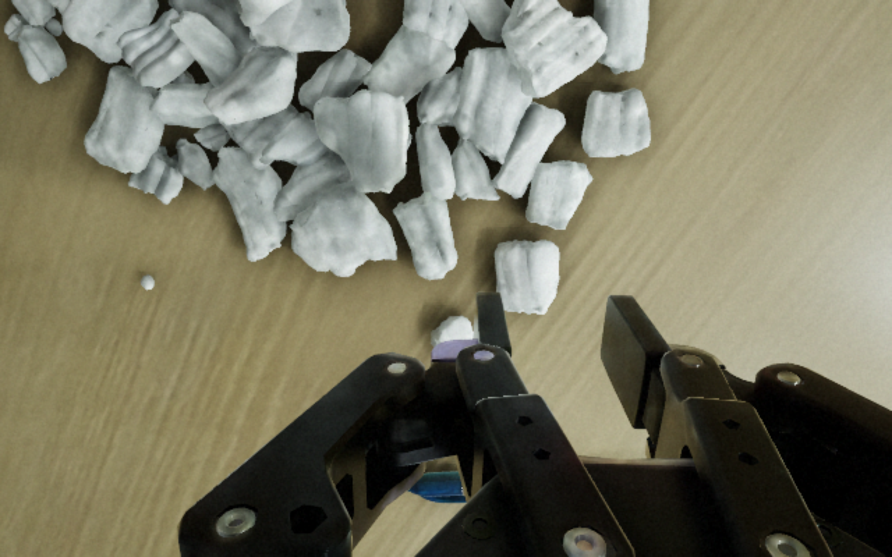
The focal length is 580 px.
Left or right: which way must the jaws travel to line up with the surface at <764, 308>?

right

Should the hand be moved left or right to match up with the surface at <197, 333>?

left

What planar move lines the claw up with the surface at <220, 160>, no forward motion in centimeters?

10.9 centimetres left, 4.0 centimetres up

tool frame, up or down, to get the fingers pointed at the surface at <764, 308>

down

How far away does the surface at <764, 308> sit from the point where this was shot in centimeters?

around 23.2 centimetres

